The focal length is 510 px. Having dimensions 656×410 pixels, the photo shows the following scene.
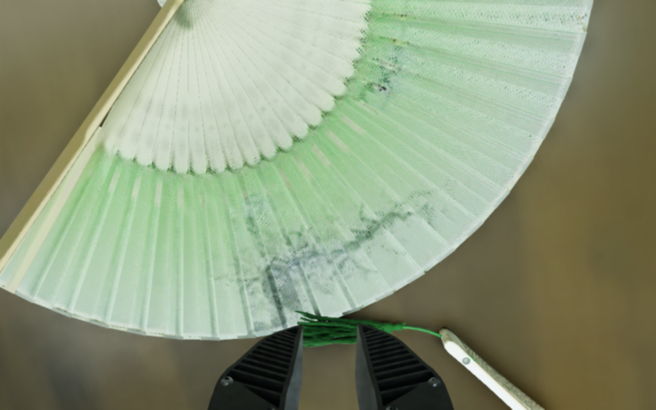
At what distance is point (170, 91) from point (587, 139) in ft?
0.720

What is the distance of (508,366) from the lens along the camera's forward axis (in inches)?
12.14

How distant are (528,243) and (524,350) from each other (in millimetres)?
67

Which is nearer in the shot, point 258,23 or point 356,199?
point 258,23

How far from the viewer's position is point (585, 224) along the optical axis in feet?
0.938

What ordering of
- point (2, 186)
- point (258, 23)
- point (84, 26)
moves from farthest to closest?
point (2, 186), point (84, 26), point (258, 23)

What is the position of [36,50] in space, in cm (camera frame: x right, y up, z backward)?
(-15.6, 8.3, -27.2)

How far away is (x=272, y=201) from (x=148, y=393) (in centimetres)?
15.3

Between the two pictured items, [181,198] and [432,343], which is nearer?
[181,198]

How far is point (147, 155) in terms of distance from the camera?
26.1 cm

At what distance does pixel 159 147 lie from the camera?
26.1 centimetres

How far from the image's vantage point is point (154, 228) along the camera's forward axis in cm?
27.8

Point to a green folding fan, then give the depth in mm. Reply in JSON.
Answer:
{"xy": [341, 330], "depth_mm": 290}

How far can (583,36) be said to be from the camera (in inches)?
9.80

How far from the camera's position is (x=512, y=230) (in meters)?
0.288

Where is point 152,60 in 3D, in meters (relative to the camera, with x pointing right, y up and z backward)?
(-0.083, 0.069, -0.242)

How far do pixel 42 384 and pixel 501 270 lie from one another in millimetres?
291

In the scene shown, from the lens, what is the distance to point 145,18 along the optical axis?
0.875 feet
